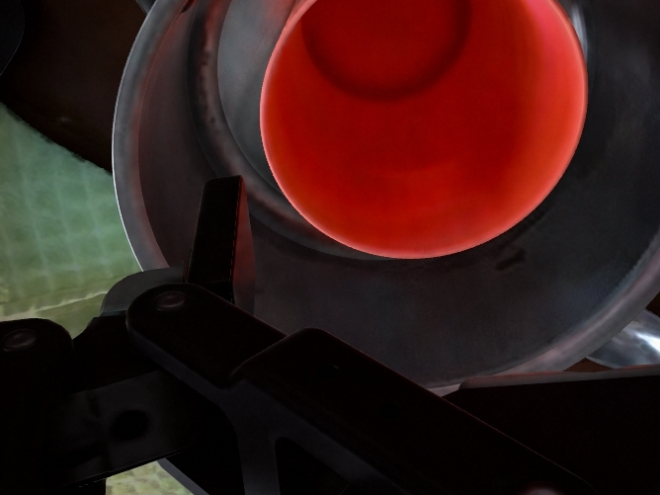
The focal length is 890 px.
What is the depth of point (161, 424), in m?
0.116
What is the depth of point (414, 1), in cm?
27.5
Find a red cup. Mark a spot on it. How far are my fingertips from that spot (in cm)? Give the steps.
Where the fingertips would meet: at (472, 172), depth ~ 17.1 cm
Red cup: at (434, 102), depth ~ 27.9 cm
Ahead = object depth - fingertip depth = 27.9 - 17.1 = 10.8 cm
Right of the fingertips ~ 0.5 cm
Down from the fingertips ~ -3.3 cm
Total distance = sqrt(ahead**2 + right**2 + down**2) = sqrt(10.8**2 + 0.5**2 + (-3.3)**2) = 11.3 cm
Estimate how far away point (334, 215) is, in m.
0.226
